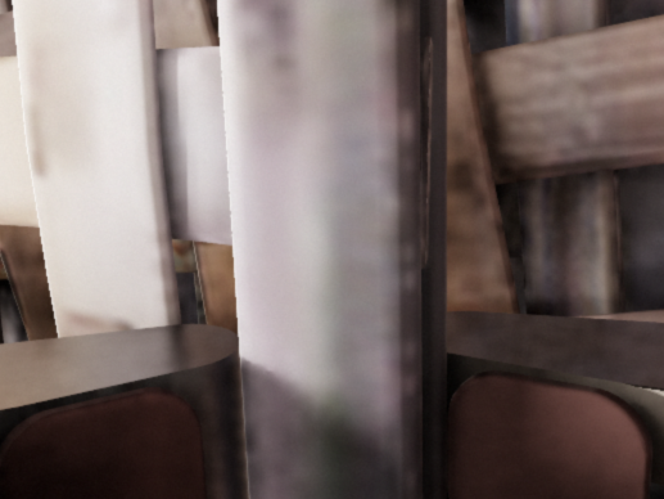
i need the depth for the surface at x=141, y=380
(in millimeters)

Approximately 132 millimetres.

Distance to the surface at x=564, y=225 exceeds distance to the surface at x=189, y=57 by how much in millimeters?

Approximately 86 millimetres.

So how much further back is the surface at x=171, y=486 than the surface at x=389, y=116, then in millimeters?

Approximately 21 millimetres.

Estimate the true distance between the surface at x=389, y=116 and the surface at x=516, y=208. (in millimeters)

Approximately 131 millimetres.

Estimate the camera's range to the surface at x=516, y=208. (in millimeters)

Approximately 239 millimetres.

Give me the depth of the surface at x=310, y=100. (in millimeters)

Approximately 121 millimetres.

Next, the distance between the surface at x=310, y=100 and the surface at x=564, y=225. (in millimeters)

Approximately 125 millimetres.

